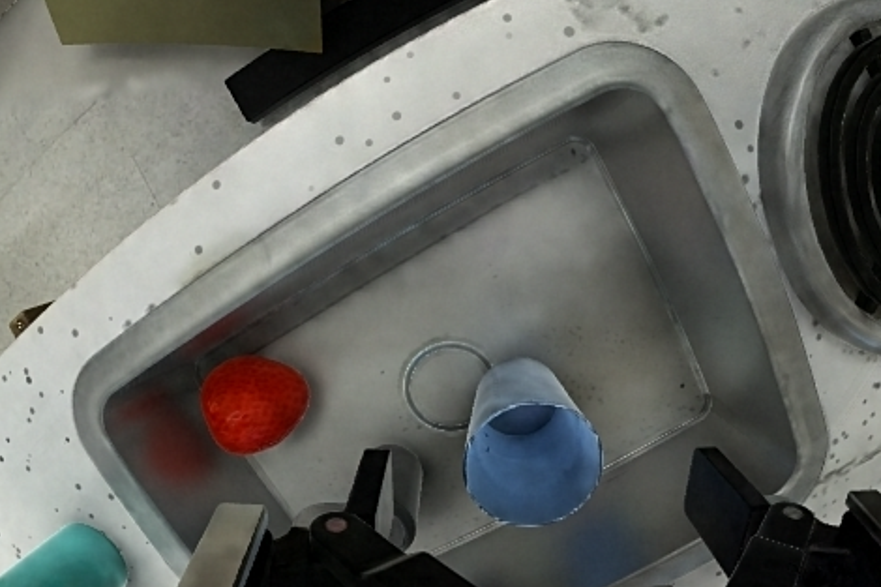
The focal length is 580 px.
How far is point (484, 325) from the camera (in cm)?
24.4
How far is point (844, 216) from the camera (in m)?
0.146
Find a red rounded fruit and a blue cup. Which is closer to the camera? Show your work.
Red rounded fruit: pixel (253, 392), depth ~ 22.2 cm
Blue cup: pixel (516, 436), depth ~ 25.5 cm
Comparison: 22.2 < 25.5
Answer: red rounded fruit
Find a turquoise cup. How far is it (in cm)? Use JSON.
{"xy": [74, 563], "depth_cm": 17.9}
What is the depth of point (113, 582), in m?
0.194
